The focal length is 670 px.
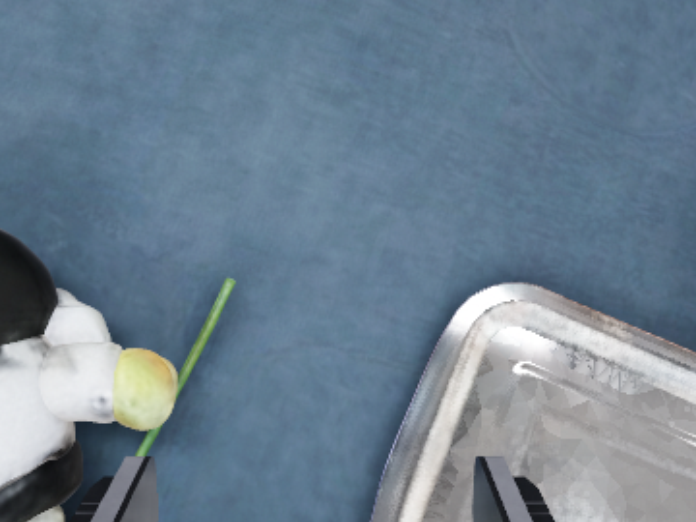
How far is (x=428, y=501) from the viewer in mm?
327

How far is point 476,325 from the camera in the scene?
12.83 inches

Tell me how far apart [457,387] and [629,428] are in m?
0.09

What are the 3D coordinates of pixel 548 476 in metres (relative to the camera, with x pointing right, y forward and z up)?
(0.097, 0.336, -0.104)

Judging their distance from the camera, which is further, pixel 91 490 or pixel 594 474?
pixel 594 474

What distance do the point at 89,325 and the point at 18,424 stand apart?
0.05m

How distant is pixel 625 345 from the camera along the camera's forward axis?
0.33 metres

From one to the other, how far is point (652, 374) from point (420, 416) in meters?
0.12

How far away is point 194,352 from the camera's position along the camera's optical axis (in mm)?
310

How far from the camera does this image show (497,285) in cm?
32.9

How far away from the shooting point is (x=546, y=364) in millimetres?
342

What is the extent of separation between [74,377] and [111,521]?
0.13m

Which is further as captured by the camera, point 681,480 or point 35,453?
point 681,480

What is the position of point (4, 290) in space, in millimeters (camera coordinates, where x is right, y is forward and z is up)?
(-135, 262, -12)

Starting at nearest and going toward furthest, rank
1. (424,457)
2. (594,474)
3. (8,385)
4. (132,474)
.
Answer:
(132,474) < (8,385) < (424,457) < (594,474)

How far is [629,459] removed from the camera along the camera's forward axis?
1.120 feet

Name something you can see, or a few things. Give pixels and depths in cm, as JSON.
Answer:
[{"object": "tulip", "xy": [203, 335], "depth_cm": 30.8}]

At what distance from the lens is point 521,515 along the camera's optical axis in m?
0.16
